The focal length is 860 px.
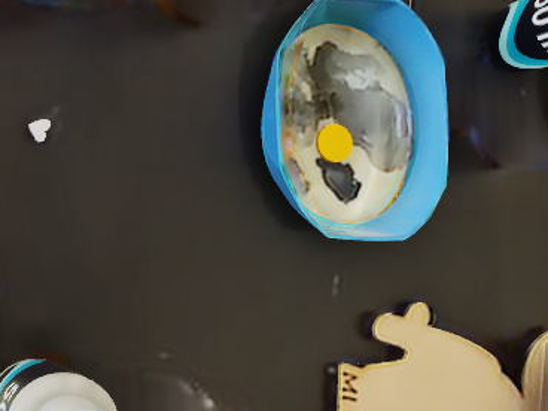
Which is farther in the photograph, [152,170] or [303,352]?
[303,352]

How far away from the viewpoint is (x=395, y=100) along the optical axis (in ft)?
1.29

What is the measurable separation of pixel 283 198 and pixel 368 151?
0.149 feet

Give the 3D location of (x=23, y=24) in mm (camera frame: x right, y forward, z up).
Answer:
(-98, 328, 71)

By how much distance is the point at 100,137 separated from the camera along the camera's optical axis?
33.8cm

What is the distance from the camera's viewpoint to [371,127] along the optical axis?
0.39m

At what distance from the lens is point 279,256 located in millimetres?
367

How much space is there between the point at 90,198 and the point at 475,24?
0.20 m

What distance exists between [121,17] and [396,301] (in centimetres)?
17.3

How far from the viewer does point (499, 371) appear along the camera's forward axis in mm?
404

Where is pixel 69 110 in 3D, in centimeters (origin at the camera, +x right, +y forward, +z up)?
(-8.1, 33.3, 3.8)

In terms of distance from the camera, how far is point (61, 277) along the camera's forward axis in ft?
1.07

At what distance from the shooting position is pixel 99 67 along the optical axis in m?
0.34

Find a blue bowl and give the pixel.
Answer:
[399, 107]

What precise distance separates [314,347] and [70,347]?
0.11 metres

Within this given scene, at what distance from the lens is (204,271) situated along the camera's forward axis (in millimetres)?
352
